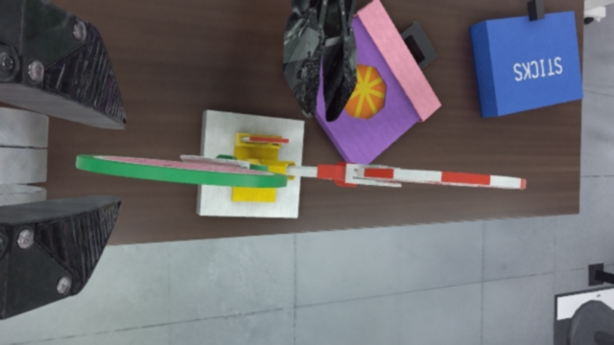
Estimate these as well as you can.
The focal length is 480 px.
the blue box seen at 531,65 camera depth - 66.2 centimeters
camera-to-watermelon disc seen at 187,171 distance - 25.2 centimeters
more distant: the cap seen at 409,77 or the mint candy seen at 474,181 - the cap
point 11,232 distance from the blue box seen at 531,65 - 68.4 centimeters
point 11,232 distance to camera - 11.9 centimeters
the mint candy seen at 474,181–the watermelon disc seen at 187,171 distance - 19.4 centimeters
